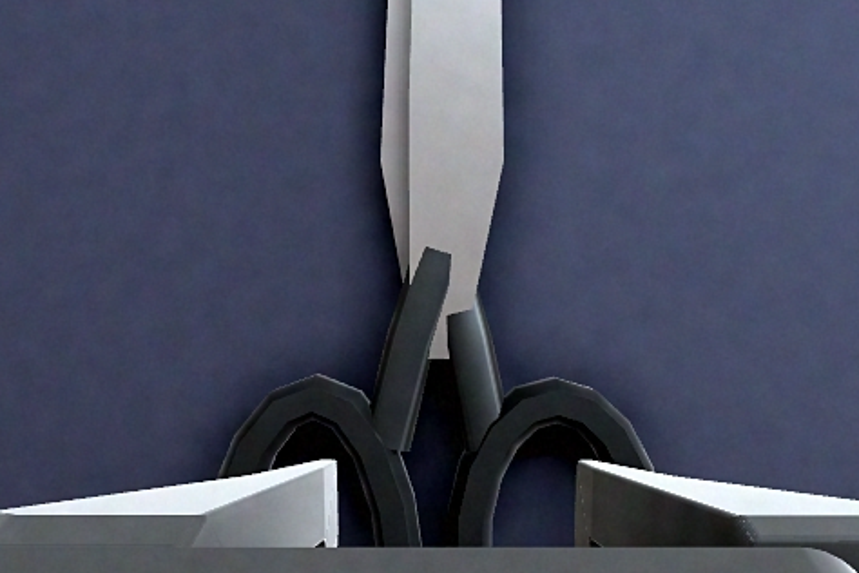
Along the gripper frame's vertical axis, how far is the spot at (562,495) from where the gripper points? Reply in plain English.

The TCP, moving up or down in the gripper's frame to center on the spot at (562,495), needs to go 0.5 inches down.

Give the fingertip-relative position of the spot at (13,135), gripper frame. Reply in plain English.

The three-part move needed to put the fingertips on the spot at (13,135) is 3.2 inches to the left, 2.0 inches up and 1.8 inches forward.

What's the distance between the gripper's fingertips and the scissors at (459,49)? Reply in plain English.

From the end effector fingertips to the scissors it is 3.1 inches.

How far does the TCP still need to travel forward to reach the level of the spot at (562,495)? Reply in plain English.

Depth-wise, along the approach, the spot at (562,495) lies in front of the fingers by 1.1 inches.

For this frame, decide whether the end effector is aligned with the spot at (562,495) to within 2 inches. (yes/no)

Yes.

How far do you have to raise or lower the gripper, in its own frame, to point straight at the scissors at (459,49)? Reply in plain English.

The up/down offset of the scissors at (459,49) from the tool axis, in gripper coordinates, is 2.6 inches up.

